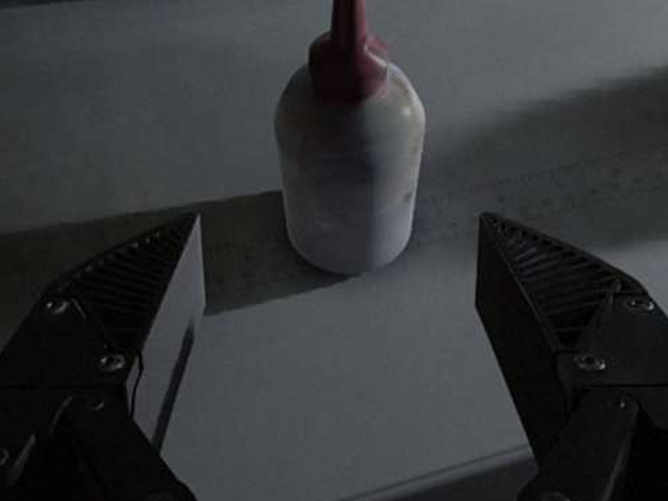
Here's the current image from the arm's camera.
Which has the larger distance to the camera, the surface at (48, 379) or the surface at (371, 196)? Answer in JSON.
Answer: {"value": "surface at (371, 196)"}
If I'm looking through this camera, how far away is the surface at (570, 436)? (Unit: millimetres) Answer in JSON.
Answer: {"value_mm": 112}
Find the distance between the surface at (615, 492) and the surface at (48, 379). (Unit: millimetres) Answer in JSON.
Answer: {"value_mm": 90}
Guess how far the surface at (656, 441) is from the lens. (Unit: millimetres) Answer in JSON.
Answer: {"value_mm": 114}
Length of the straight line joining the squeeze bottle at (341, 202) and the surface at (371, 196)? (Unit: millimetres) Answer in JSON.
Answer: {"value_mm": 10}
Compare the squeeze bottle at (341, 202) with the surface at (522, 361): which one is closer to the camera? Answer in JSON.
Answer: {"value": "surface at (522, 361)"}
